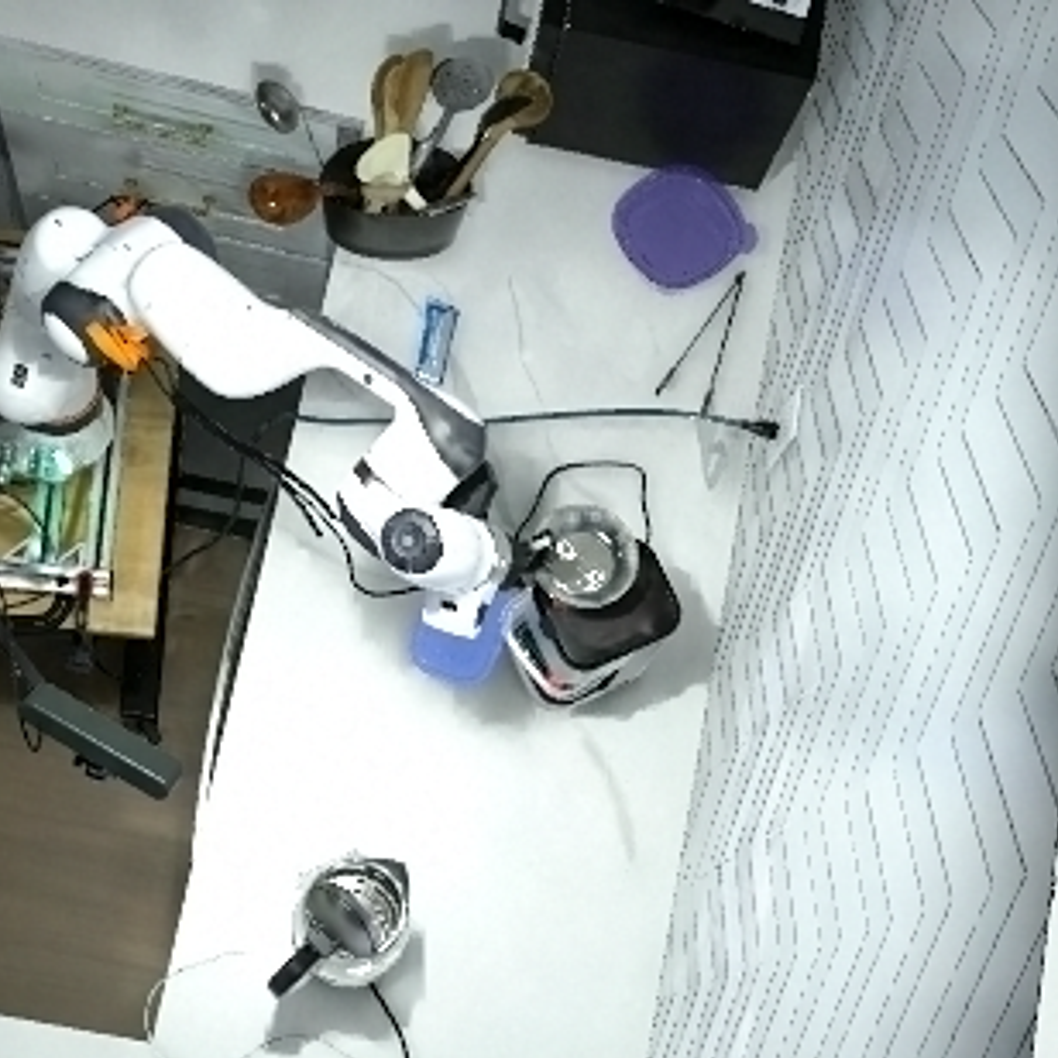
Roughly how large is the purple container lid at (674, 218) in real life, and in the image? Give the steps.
Actual size ≈ 17.7 cm
Edges: (646, 175), (711, 274)
Size in pixels = √((711 - 646)² + (274 - 175)²) = 118 px
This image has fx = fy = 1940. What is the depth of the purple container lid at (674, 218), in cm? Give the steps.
Depth = focal length · actual size / size in pixels = 1940 · 17.7 / 118 = 291.0 cm
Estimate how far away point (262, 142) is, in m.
2.967
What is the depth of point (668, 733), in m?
2.671
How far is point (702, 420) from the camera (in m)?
2.560
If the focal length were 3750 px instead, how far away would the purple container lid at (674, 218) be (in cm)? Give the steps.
Depth = focal length · actual size / size in pixels = 3750 · 17.7 / 118 = 562.5 cm
